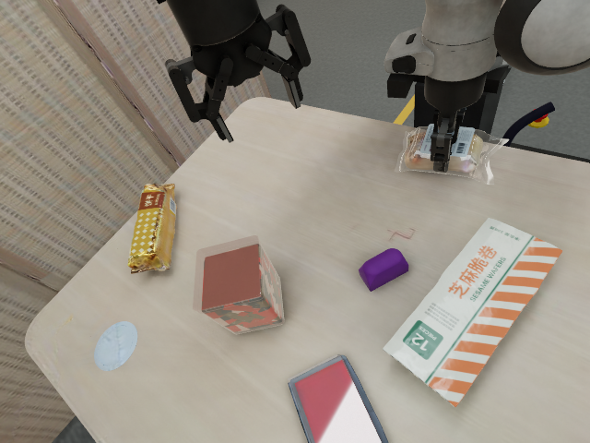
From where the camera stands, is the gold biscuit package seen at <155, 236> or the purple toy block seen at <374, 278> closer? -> purple toy block
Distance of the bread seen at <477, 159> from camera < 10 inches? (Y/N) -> N
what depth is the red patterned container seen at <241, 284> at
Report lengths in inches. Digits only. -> 15.9
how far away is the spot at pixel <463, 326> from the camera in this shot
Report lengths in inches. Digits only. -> 14.6
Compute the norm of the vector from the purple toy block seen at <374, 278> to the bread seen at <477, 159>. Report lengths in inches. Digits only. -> 9.7
